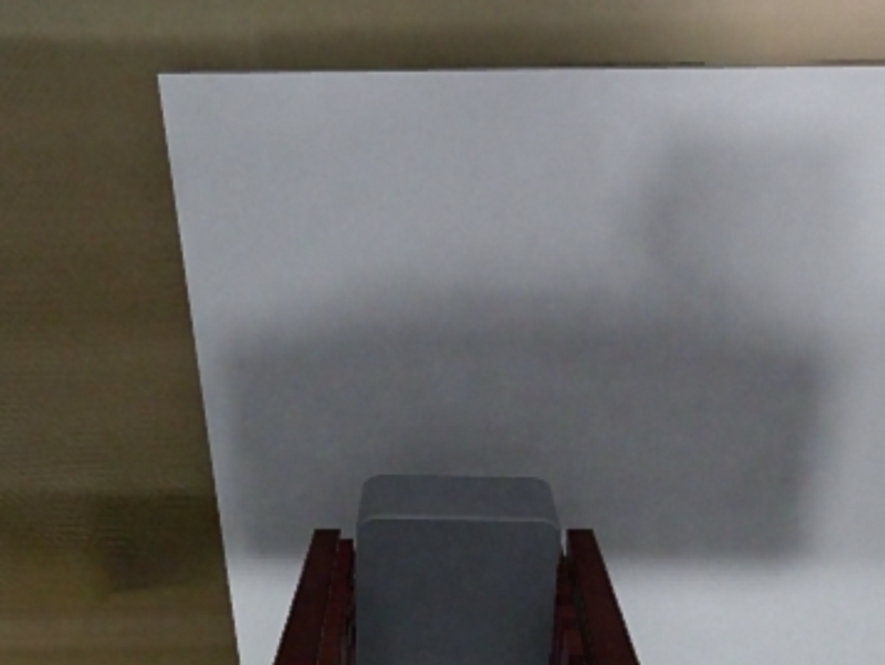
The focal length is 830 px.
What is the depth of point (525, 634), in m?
0.116
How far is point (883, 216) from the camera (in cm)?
12.7
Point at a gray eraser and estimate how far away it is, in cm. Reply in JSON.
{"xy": [446, 599], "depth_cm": 11.4}
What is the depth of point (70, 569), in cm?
15.5
